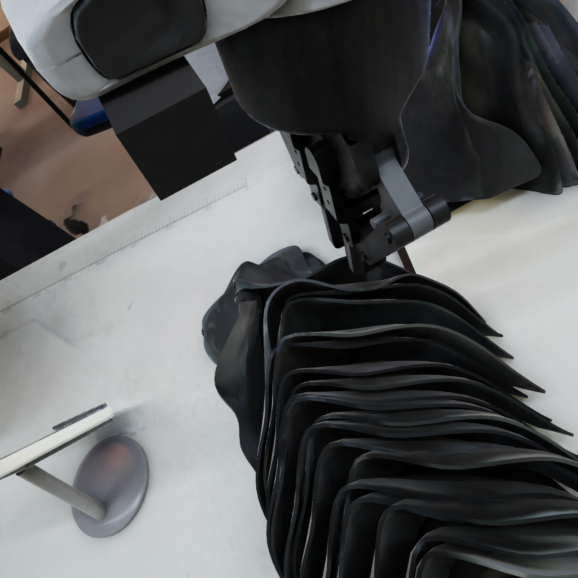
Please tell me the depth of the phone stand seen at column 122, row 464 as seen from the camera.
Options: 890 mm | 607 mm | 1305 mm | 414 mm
414 mm
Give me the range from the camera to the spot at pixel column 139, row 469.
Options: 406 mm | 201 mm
406 mm
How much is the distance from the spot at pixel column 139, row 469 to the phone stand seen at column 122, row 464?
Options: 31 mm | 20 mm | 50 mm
20 mm
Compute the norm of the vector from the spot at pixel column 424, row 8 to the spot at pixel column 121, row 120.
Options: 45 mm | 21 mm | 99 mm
99 mm
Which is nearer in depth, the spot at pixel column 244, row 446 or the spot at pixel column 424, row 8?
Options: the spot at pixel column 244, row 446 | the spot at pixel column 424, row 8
the spot at pixel column 424, row 8
